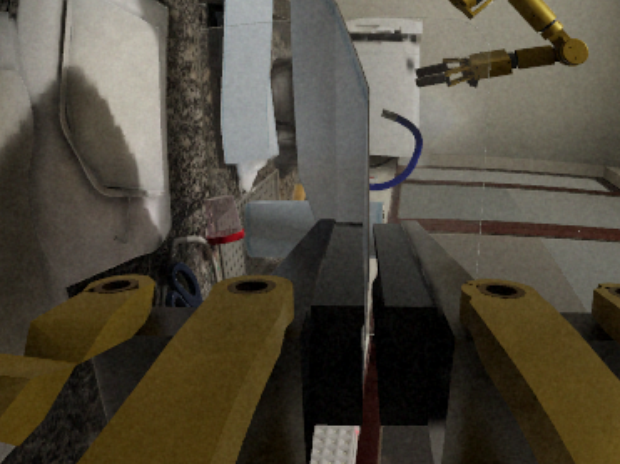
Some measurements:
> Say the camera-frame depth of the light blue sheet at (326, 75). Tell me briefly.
Estimated at 288 mm.
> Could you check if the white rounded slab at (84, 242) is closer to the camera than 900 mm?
Yes
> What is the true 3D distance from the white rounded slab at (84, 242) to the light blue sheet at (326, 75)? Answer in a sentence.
My estimate is 250 mm.
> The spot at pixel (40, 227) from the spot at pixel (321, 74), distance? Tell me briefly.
About 233 mm, straight-line.
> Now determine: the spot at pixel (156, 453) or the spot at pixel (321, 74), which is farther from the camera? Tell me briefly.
Farther: the spot at pixel (321, 74)
